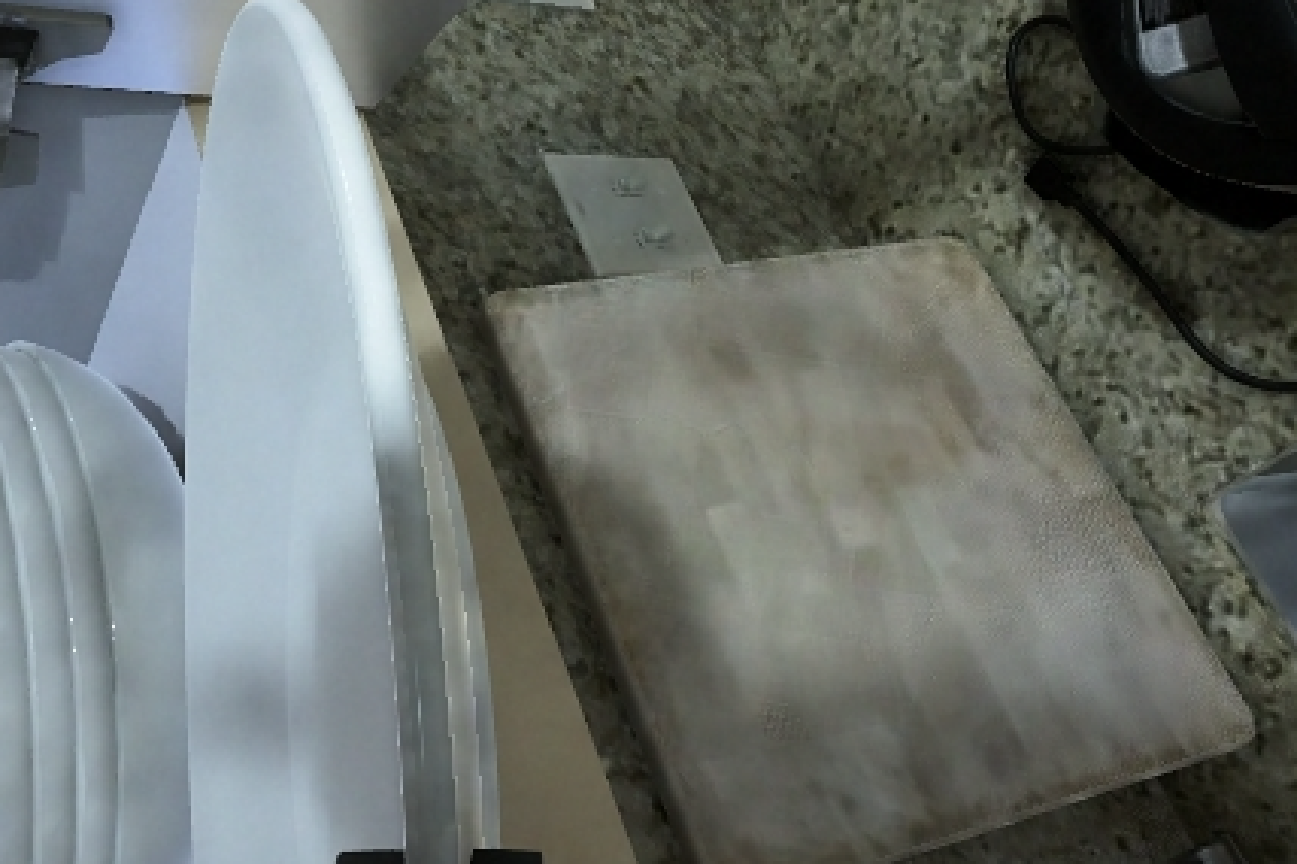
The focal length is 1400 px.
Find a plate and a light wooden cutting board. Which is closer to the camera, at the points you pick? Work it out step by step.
Plate: at (319, 422), depth ≈ 23.0 cm
Light wooden cutting board: at (780, 438), depth ≈ 84.8 cm
Comparison: 23.0 < 84.8
Closer to the camera: plate
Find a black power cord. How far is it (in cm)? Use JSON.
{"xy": [1046, 177], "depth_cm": 91.5}
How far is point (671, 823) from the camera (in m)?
0.714
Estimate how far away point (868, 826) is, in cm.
72.3
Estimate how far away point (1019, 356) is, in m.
0.937
